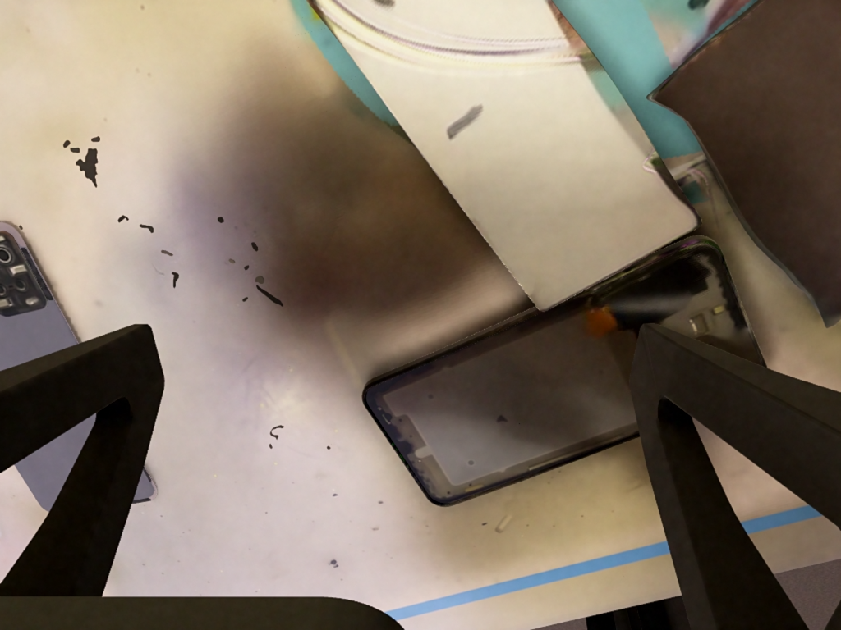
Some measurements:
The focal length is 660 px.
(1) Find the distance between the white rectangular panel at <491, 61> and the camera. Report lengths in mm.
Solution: Approximately 241 millimeters
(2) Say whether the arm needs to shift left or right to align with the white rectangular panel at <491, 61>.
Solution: Right
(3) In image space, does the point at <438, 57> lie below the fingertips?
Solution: No
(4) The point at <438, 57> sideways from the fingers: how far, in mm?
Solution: Right: 11 millimeters
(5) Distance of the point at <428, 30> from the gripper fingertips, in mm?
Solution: Approximately 160 millimeters
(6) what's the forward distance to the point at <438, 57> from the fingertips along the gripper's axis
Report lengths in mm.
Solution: Approximately 155 millimeters
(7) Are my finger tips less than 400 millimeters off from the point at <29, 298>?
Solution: Yes
